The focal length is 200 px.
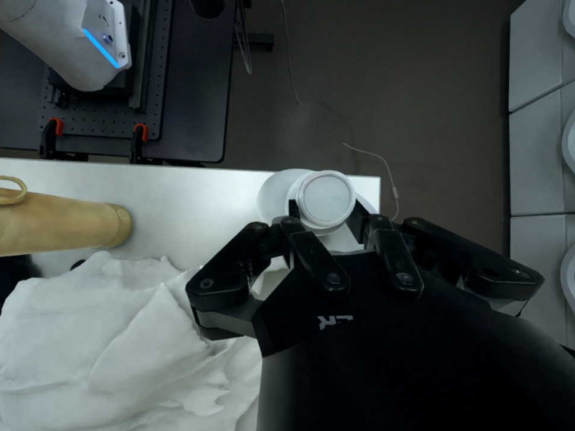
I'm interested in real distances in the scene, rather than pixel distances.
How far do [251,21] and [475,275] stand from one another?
78.90 inches

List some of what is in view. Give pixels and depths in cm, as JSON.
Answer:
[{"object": "yellow water bottle", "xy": [39, 231], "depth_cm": 28.0}]

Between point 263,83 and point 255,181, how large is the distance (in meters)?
1.304

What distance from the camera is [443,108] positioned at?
143.4cm

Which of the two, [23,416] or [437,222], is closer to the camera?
[23,416]

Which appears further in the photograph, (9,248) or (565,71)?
(565,71)

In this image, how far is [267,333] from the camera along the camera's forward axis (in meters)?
0.061

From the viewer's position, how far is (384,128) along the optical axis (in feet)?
4.670

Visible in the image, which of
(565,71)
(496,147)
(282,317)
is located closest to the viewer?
(282,317)

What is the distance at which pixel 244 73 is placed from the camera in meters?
1.451

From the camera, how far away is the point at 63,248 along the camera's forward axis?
1.082ft

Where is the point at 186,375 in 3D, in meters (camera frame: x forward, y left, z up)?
(0.269, 0.135, -0.216)

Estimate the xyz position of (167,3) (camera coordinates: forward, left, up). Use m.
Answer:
(0.544, 0.310, 0.549)

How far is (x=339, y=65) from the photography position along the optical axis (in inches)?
57.35

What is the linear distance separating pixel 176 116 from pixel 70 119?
0.257 m

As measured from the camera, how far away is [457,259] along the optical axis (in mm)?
95

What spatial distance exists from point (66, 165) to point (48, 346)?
0.405m

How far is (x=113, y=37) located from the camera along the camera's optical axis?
467mm
